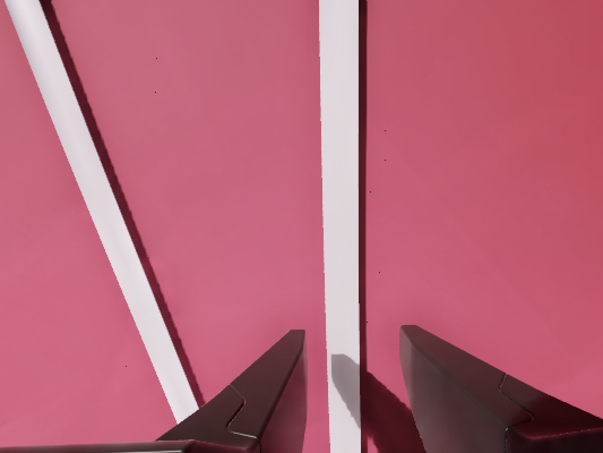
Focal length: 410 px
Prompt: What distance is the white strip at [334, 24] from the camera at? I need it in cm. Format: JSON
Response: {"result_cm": 10.0}

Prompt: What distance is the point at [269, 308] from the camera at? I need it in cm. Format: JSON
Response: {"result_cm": 12.0}

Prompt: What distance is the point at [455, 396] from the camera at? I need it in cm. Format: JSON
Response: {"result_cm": 7.2}

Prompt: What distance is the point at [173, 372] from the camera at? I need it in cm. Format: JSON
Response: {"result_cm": 12.3}

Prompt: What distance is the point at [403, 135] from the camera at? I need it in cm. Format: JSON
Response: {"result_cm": 10.8}

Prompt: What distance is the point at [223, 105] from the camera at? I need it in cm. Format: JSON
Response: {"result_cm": 10.7}

